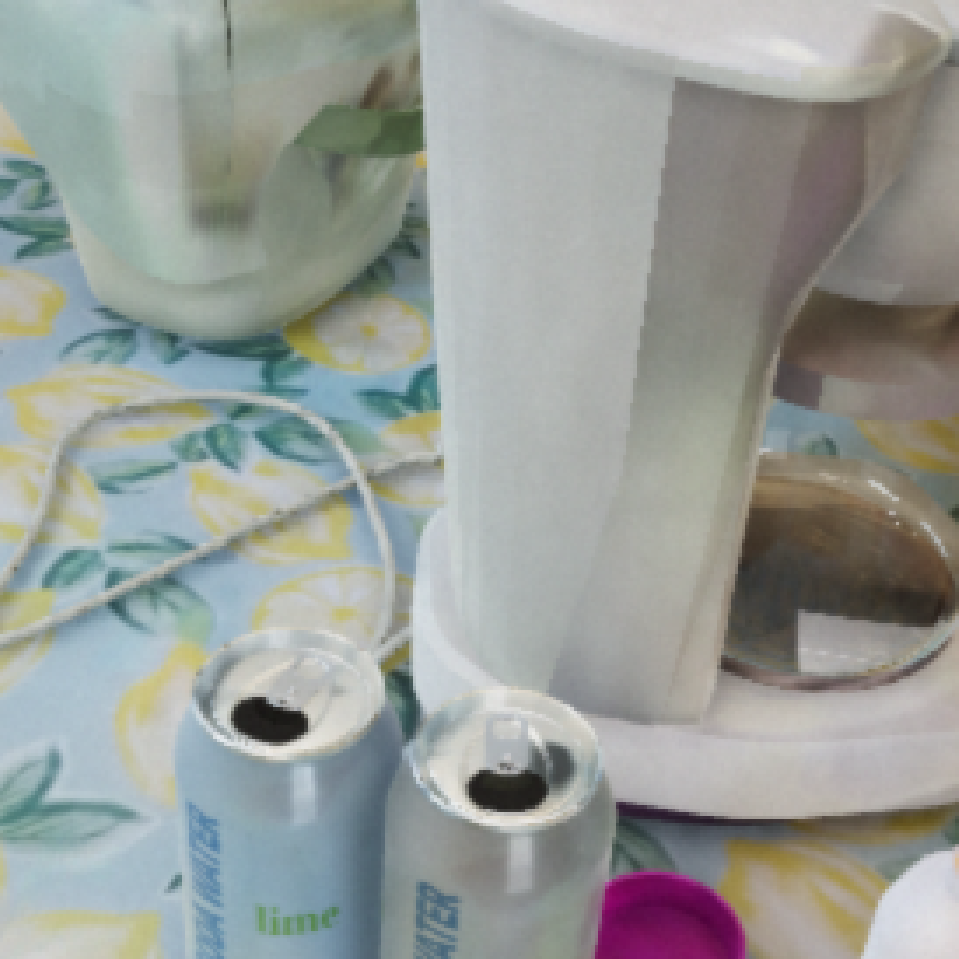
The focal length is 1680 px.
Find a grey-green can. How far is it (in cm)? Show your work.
Pixel: (516, 838)
Opposite edges: (381, 889), (605, 898)
Size in the image = √((605 − 381)² + (898 − 889)²) = 224 px
Actual size ≈ 6.4 cm
Depth = focal length × actual size / size in the image = 1680 × 6.4 / 224 = 48.0 cm
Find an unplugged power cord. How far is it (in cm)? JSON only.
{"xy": [393, 645], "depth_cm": 64.7}
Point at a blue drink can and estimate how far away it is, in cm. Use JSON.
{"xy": [257, 943], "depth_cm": 49.2}
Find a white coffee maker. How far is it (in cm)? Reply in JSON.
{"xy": [603, 379], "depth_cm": 49.6}
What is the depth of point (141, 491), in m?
0.73
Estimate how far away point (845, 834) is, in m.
0.63
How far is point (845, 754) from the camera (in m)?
0.60
